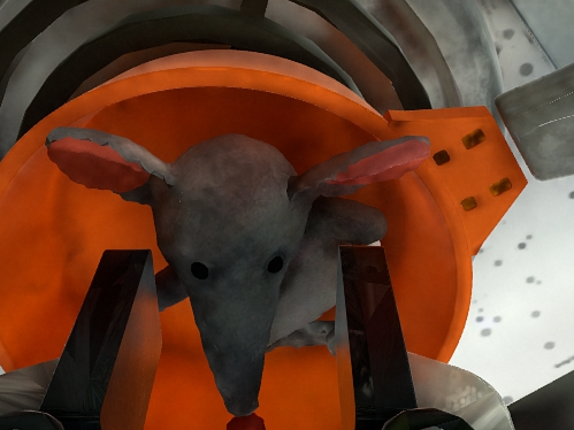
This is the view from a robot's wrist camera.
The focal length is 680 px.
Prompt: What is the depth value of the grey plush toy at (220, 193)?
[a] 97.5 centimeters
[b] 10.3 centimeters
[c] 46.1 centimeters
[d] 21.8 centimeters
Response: [b]

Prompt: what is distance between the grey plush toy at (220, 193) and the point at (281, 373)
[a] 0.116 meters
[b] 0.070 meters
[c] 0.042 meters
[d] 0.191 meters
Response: [b]

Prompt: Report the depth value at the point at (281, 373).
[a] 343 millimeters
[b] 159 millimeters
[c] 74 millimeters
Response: [b]

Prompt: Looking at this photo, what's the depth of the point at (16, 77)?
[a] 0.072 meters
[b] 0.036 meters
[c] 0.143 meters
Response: [c]

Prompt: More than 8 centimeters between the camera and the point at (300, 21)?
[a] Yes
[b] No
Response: [a]

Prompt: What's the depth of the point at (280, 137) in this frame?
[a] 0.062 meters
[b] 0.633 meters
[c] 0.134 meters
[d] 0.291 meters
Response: [c]

